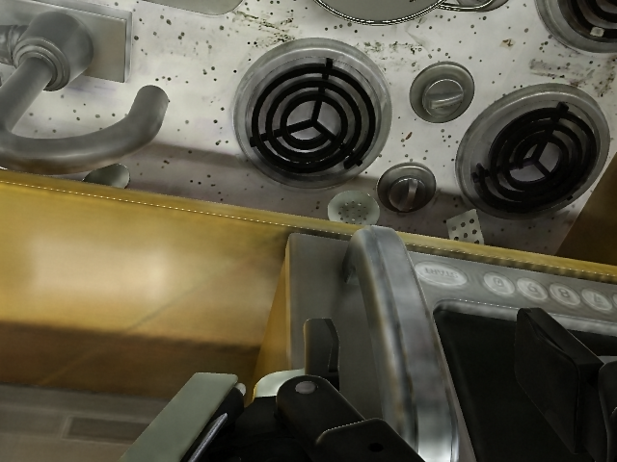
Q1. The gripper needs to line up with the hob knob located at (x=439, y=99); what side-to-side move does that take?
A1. 77 mm to the right or so.

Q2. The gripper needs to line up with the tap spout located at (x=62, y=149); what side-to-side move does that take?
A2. 156 mm to the left or so.

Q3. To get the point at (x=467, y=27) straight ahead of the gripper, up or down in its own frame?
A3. To aim directly at the point at (x=467, y=27), the end effector must shift, in its own frame, up.

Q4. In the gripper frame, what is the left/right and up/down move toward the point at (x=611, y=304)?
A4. The alignment correction needed for the point at (x=611, y=304) in the gripper's own frame is 110 mm to the right and 29 mm down.

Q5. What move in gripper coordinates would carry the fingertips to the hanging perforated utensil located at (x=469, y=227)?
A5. Move the gripper 102 mm to the right, 43 mm down and 306 mm forward.

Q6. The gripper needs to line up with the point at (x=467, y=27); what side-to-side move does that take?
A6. 96 mm to the right or so.

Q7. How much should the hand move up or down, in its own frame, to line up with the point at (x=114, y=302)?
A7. The up/down move of the end effector in its own frame that lines it up with the point at (x=114, y=302) is 34 mm down.

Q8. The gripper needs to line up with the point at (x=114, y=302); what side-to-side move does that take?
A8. 127 mm to the left or so.

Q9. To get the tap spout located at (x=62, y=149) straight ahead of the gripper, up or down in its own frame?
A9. The gripper should go up.

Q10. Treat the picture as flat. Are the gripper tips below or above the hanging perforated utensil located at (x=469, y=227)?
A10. The gripper tips appear below the hanging perforated utensil located at (x=469, y=227) in the picture.

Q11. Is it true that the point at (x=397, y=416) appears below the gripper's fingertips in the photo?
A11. Yes.

